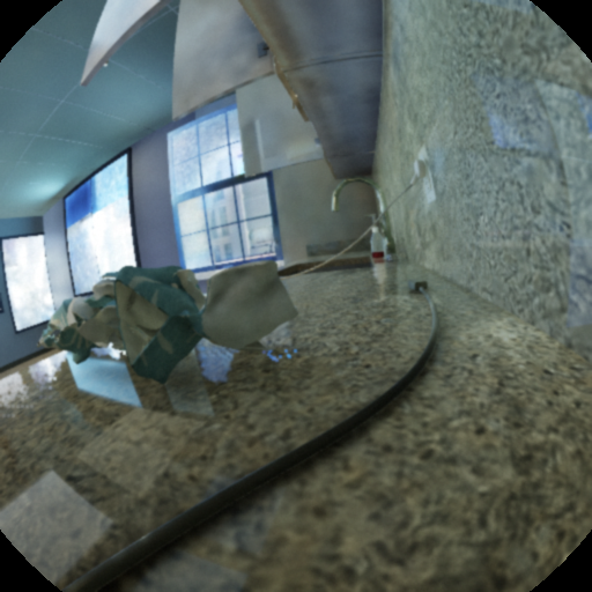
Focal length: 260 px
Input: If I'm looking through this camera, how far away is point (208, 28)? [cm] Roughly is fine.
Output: 52
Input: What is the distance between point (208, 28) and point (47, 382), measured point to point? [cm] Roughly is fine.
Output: 109
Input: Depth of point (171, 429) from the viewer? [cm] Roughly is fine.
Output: 12
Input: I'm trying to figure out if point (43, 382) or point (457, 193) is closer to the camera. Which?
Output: point (43, 382)
